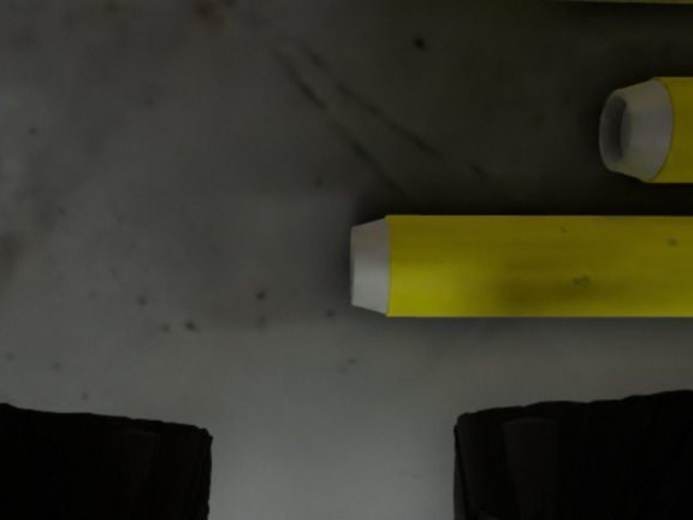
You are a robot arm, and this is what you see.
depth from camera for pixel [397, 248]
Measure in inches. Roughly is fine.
4 inches.
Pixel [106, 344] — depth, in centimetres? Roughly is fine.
11 centimetres.
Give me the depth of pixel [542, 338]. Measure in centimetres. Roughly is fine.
12 centimetres.
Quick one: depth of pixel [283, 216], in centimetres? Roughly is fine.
11 centimetres.
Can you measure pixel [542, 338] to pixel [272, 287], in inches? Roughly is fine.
2 inches.
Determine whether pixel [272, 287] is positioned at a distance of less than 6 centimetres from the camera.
No.
